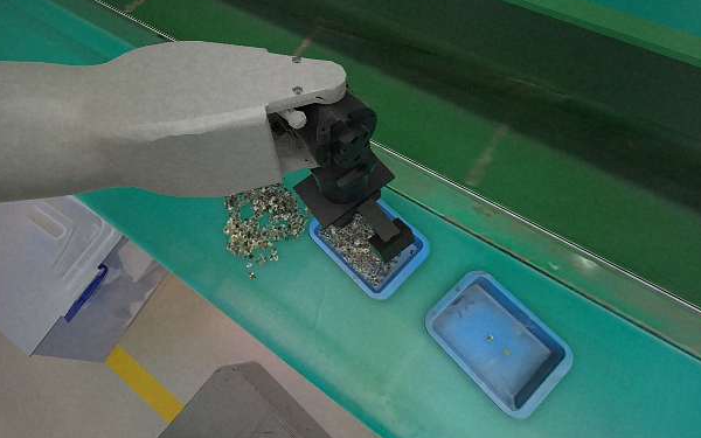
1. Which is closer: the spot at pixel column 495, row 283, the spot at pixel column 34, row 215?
the spot at pixel column 495, row 283
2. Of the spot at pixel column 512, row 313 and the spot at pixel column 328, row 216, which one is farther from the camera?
the spot at pixel column 512, row 313
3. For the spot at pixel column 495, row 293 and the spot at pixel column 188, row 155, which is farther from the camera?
the spot at pixel column 495, row 293
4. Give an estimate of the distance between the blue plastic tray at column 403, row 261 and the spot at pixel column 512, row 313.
15.9cm
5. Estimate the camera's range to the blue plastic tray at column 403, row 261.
49.3cm
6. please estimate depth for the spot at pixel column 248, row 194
54.5cm
